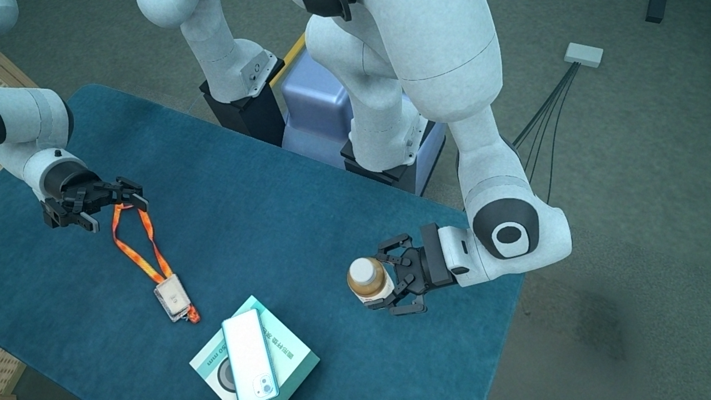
Input: Note to self: check how much farther the white badge at (174, 303) is from the camera than the smartphone at (249, 368).
Output: 18.0 cm, approximately.
Input: Can you estimate how far the white badge at (174, 303) is from point (244, 87)?
Output: Roughly 60.2 cm in a straight line.
Input: which of point (295, 338) and point (130, 176) does the camera see from farther away
Output: That's point (130, 176).
Input: depth of point (253, 51)
Output: That's 115.4 cm.
Input: Which one's nearer, point (431, 31) or point (244, 87)?
Output: I'd say point (431, 31).
